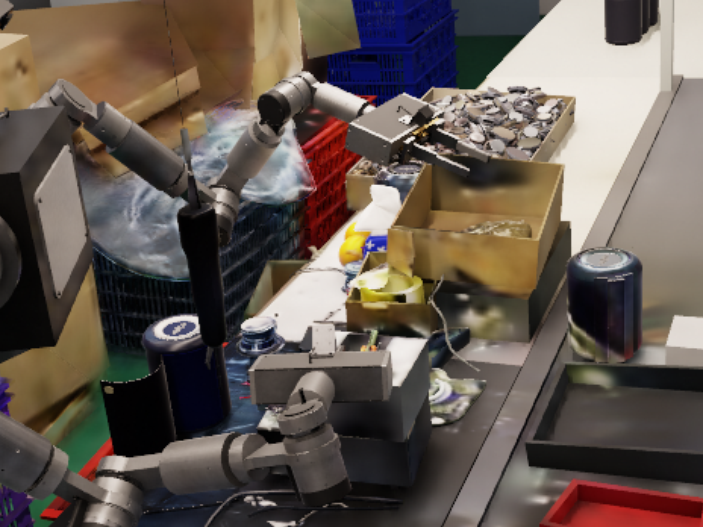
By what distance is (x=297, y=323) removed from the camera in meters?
2.03

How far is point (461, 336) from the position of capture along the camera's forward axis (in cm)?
187.9

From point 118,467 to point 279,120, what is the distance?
0.66m

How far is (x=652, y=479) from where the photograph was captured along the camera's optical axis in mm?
1519

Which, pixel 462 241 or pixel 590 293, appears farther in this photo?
pixel 462 241

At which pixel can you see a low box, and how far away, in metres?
(459, 303), 1.898 metres

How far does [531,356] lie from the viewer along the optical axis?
1.82m

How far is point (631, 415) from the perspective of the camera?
165.1 cm

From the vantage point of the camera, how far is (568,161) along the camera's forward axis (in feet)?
8.72

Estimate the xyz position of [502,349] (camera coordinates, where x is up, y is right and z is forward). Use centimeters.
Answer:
(-13.5, 23.8, 187.6)

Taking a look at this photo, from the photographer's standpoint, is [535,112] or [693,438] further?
[535,112]

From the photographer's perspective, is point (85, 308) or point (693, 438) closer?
point (693, 438)

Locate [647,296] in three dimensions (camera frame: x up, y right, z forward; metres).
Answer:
(-0.055, 0.498, 2.002)

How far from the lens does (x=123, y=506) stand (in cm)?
133.1

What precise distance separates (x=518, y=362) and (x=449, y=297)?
0.517 ft

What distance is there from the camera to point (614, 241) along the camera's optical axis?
2225 millimetres

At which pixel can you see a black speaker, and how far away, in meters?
[593,276], 1.746 meters

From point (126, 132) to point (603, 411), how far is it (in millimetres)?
854

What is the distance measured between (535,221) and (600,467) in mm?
684
